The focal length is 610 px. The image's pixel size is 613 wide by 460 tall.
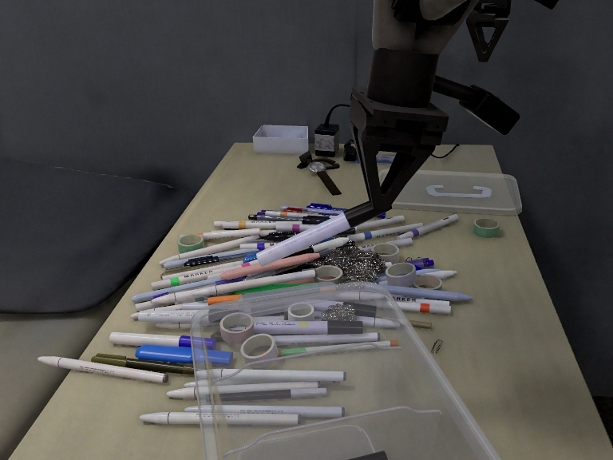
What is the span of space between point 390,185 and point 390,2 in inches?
6.49

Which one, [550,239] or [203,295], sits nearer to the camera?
[203,295]

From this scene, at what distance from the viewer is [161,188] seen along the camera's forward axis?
1613 millimetres

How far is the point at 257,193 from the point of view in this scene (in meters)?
1.216

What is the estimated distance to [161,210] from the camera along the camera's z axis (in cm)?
157.5

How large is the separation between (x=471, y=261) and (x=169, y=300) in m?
0.458

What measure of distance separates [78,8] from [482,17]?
0.974 m

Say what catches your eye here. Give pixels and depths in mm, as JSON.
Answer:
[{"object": "white pen", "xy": [127, 373], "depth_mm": 724}, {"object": "translucent box lid", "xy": [413, 196], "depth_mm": 1171}, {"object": "green tape roll", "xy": [482, 227], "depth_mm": 1051}, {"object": "pale blue pen", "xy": [144, 295], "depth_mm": 873}, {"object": "pink pen", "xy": [227, 274], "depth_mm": 887}]

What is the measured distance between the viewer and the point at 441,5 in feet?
1.447

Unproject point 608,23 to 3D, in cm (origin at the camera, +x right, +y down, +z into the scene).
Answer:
(64.9, -44.3, 132.0)

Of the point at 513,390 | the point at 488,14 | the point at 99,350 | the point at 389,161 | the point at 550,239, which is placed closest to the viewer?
the point at 513,390

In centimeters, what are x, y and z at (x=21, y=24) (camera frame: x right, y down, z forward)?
(-70.3, -50.6, 151.4)

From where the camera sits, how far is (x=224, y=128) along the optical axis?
5.114ft

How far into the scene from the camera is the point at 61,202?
155.2cm

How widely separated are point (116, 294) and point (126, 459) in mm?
960

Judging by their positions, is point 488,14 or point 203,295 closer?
point 203,295

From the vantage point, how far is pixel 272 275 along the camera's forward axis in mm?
903

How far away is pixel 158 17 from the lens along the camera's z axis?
4.781 ft
